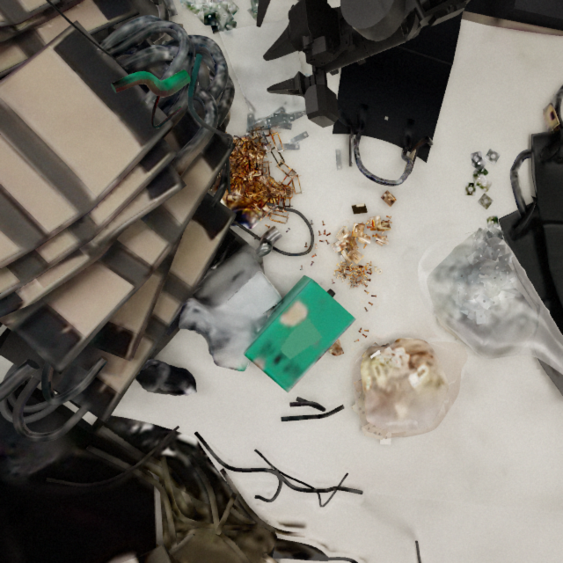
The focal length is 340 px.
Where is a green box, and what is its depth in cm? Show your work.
Position in the image: (318, 317)
Opposite edges: (262, 371), (334, 292)
Span in the image = √((334 − 262)² + (371 − 292)²) = 107 px
True span ≈ 17.6 cm
Depth = focal length × true span / span in the image = 340 × 17.6 / 107 = 55.9 cm
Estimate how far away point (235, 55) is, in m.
0.57
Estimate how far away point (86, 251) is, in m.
0.44
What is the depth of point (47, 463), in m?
0.56
